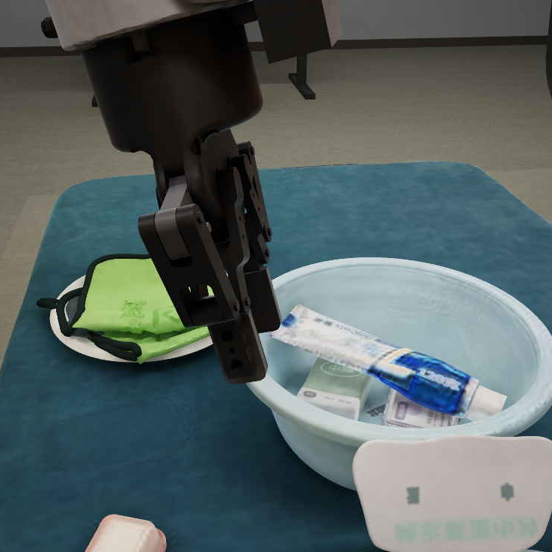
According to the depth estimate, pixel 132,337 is 652 mm from the camera.
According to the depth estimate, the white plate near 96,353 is 625 mm from the camera.
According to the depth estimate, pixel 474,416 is 516 mm from the camera.
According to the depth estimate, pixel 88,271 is 739 mm from the camera.
